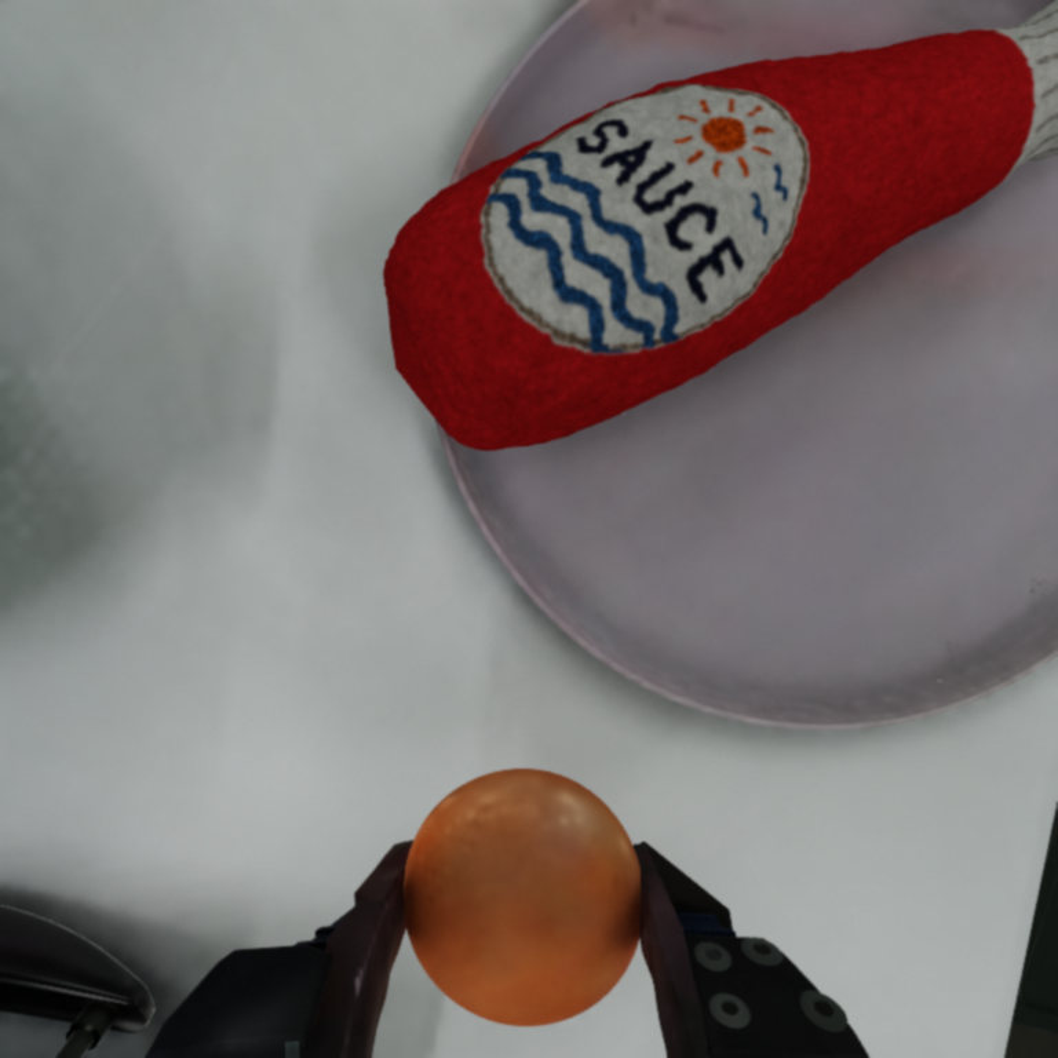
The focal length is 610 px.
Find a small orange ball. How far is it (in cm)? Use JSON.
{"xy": [543, 915], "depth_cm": 13.0}
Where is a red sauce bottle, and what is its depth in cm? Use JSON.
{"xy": [551, 251], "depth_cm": 13.5}
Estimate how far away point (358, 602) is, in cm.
21.8
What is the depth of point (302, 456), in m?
0.216
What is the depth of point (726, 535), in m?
0.217
